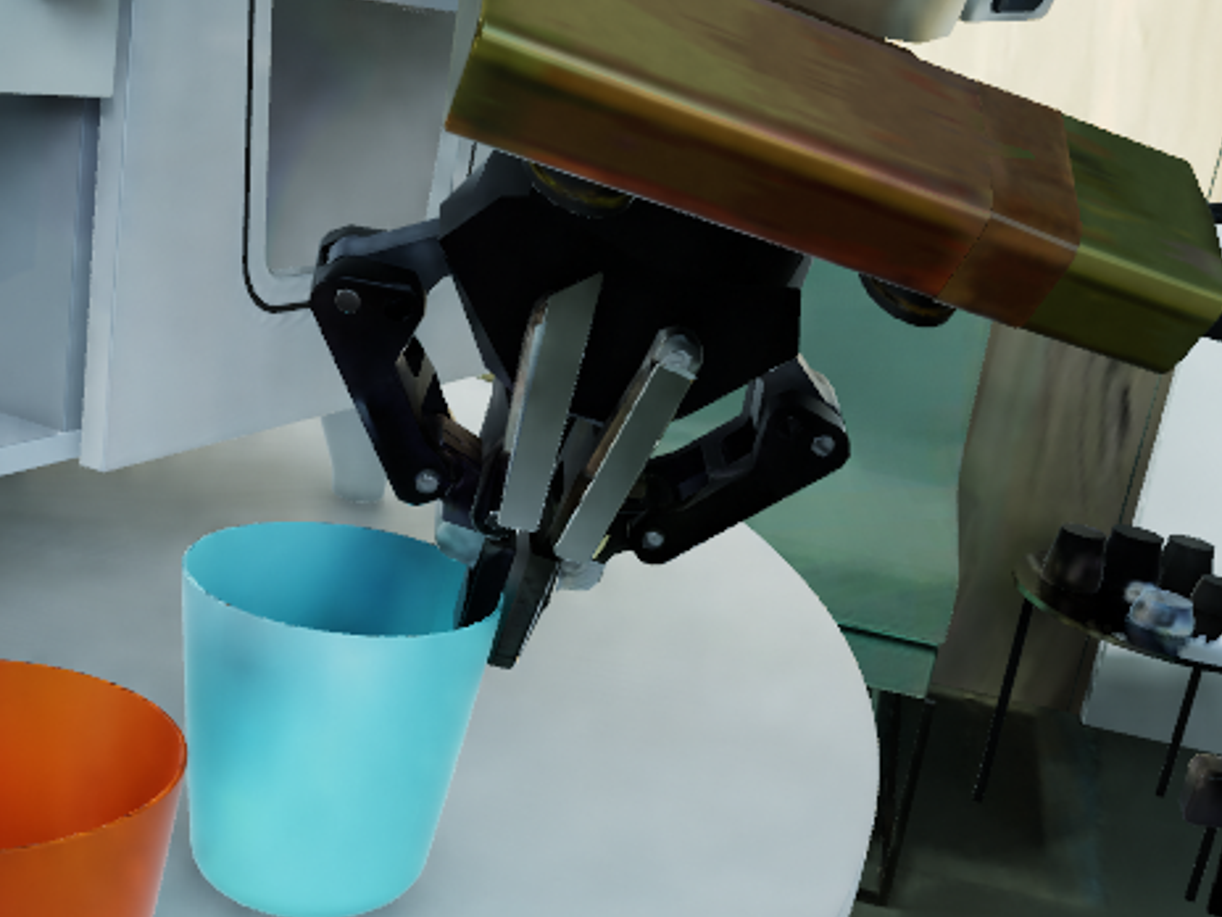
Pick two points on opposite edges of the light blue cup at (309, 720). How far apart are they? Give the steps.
Physical size ≈ 6.6 cm
Opposite edges: (186, 720), (468, 720)
Size in pixels = 468 - 186 = 282 px
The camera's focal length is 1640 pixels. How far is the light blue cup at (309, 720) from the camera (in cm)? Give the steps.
Distance from the camera = focal length * physical size / size in pixels = 1640 * 6.6 / 282 = 38.4 cm
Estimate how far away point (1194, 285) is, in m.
0.280
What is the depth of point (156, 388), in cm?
51.0
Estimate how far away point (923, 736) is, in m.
1.912
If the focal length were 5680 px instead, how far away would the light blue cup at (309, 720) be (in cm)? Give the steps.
Distance from the camera = focal length * physical size / size in pixels = 5680 * 6.6 / 282 = 132.9 cm
